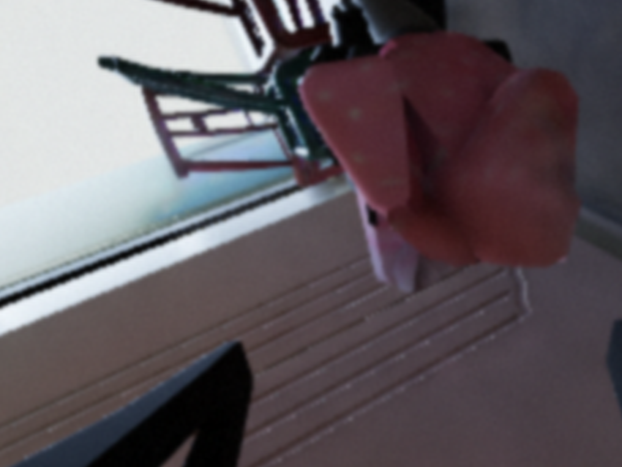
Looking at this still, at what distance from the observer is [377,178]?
5.22 inches

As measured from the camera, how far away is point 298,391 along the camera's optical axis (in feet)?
1.82

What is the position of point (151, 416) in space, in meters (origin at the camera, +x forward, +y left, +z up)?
(0.084, 0.023, -0.029)

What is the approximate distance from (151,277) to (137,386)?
0.29m

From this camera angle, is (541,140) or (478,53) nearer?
(541,140)

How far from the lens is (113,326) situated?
840 mm

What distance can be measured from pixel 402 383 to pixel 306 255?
35.6 cm

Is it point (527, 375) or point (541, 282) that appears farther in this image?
point (541, 282)

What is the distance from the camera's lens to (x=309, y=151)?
1338 mm

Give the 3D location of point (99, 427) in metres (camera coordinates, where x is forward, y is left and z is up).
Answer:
(0.083, 0.029, -0.030)

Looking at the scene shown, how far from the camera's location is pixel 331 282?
0.72m

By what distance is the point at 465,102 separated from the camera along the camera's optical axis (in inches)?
5.29

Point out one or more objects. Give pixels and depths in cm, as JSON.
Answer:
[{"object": "green wooden chair", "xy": [167, 83], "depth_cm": 127.3}]

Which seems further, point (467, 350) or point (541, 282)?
point (541, 282)

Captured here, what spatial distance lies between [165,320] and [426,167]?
715mm

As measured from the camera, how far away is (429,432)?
43.3cm

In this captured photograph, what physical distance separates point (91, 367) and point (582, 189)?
793mm

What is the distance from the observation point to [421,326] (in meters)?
0.56
